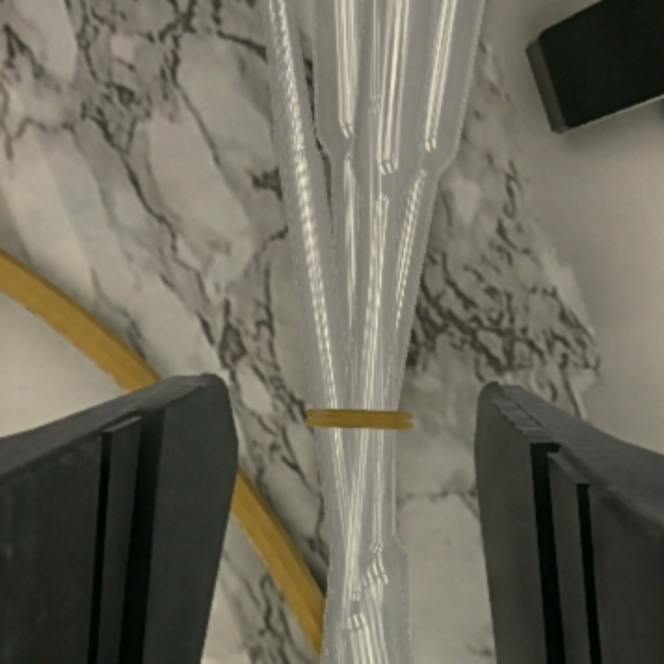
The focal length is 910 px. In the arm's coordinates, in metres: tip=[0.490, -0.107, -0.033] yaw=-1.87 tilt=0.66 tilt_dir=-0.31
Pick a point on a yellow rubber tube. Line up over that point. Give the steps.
Yellow rubber tube: at (47, 307)
Spot straight below the gripper: (366, 323)
Error right in the picture ≈ -0.058 m
Error up in the picture ≈ 0.002 m
Picture right, in the arm's axes = (cos(yaw), sin(yaw)) = (cos(-1.87), sin(-1.87)) = (-0.295, -0.956)
Picture up, in the arm's axes = (-sin(yaw), cos(yaw)) = (0.956, -0.295)
Move = error right × picture right + error up × picture up = -0.058 × (-0.295, -0.956) + 0.002 × (0.956, -0.295) = (0.019, 0.055) m
Target = tip + move = (0.490, -0.107) + (0.019, 0.055) = (0.509, -0.052) m
Distance to move = √(0.019² + 0.055²) = 0.058 m
Lined up before moving (within 0.02 m)? 0.058 ≥ 0.02, so no
